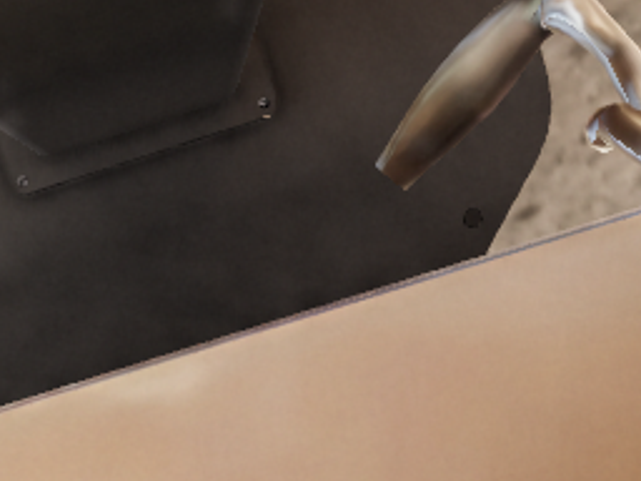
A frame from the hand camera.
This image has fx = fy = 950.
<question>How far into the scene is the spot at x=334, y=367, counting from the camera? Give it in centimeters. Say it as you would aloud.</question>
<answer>seventeen centimetres</answer>
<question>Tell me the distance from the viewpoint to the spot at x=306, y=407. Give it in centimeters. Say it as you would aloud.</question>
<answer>seventeen centimetres</answer>
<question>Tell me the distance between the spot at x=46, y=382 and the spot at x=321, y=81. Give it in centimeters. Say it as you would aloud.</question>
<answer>twenty-six centimetres</answer>
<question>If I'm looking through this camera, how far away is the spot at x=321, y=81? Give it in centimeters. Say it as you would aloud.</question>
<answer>sixty-three centimetres</answer>
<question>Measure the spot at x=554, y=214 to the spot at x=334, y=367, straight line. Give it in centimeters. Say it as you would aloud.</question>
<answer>seventy-eight centimetres</answer>
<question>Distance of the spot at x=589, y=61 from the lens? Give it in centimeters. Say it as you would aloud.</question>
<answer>ninety-two centimetres</answer>
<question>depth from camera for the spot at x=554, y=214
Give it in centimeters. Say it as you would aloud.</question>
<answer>ninety-two centimetres</answer>
